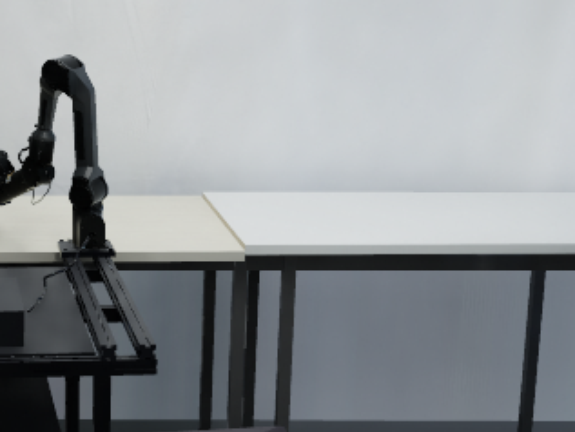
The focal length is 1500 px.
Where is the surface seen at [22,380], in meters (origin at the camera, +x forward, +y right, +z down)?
(3.225, -0.577, 0.358)

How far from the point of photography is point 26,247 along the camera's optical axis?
3.51m

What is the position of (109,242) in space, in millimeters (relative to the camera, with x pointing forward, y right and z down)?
(3482, -415, 61)

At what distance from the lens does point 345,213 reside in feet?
13.14

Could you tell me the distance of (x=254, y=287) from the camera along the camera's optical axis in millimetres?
4178

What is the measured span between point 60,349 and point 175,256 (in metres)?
0.82

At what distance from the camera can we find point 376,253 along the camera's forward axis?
364.8 cm

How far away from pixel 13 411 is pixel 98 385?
1.241ft

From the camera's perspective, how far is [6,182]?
3.48 meters

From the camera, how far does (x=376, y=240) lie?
3686mm

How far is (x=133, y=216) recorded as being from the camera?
12.849 ft

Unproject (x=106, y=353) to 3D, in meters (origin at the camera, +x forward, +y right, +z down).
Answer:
(2.710, -0.330, 0.250)

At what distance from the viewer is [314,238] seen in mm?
3677

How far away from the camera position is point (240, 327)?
12.073ft
